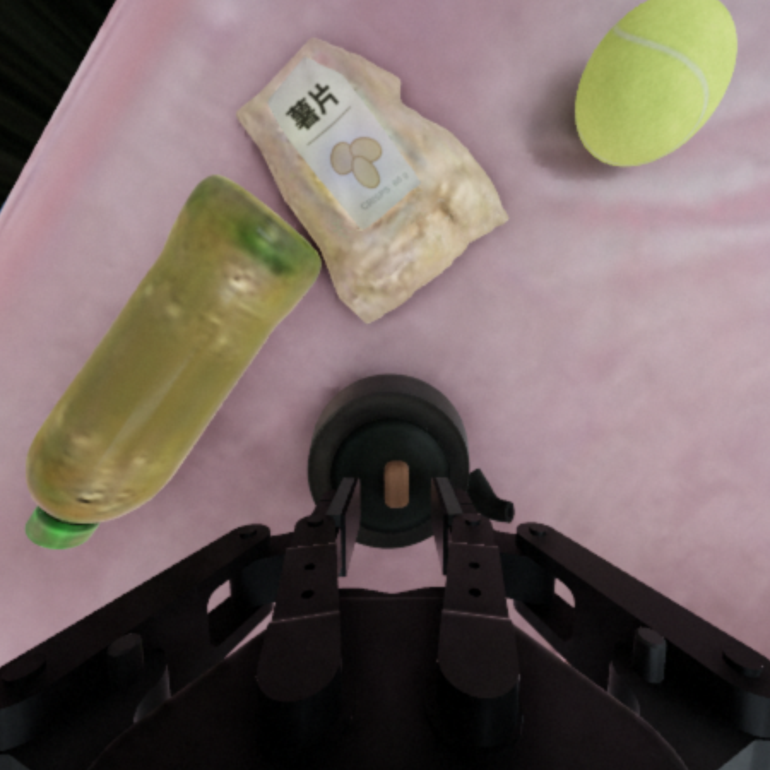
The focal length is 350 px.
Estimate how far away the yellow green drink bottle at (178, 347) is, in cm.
16.9
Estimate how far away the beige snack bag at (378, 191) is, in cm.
19.0
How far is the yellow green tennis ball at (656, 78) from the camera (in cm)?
16.3
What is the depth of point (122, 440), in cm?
16.6
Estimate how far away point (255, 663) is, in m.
0.06
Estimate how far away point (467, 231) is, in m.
0.20
